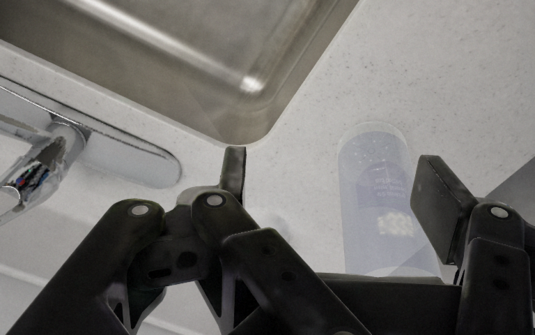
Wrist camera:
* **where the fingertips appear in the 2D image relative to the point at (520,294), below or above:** above
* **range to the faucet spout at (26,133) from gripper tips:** 37.3 cm
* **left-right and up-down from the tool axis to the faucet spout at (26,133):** 25.0 cm left / 9.2 cm down
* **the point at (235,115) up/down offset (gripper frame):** 12.9 cm down
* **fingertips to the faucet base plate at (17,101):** 41.8 cm
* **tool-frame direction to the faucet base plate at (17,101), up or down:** down
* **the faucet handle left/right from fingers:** 24.1 cm left
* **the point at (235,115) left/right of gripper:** left
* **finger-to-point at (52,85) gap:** 40.3 cm
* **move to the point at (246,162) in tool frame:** 4.3 cm left / 15.3 cm down / 32.1 cm forward
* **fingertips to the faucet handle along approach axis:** 23.0 cm
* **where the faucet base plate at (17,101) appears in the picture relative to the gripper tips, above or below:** above
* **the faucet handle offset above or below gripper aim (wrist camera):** 12.3 cm down
